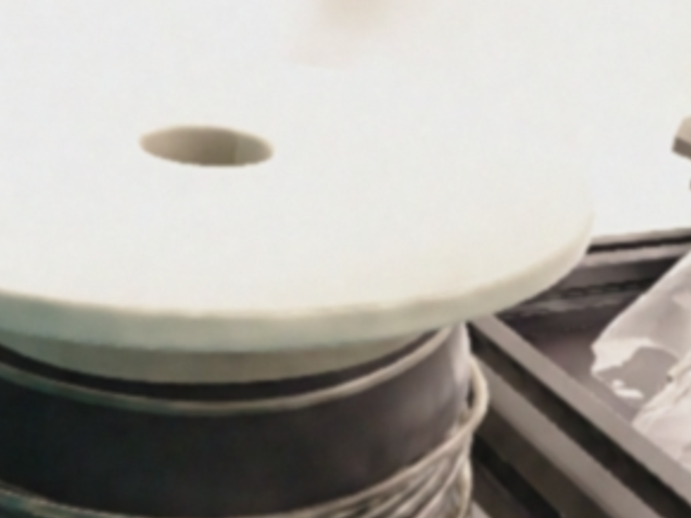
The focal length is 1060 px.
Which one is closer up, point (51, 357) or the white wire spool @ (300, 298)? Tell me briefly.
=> The white wire spool @ (300, 298), it seems.
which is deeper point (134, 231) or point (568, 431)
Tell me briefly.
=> point (568, 431)
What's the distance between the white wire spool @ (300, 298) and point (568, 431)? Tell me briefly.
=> Looks like 4 in.
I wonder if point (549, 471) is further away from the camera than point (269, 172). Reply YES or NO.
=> YES.
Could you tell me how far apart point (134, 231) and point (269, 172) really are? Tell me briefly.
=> About 1 in apart.
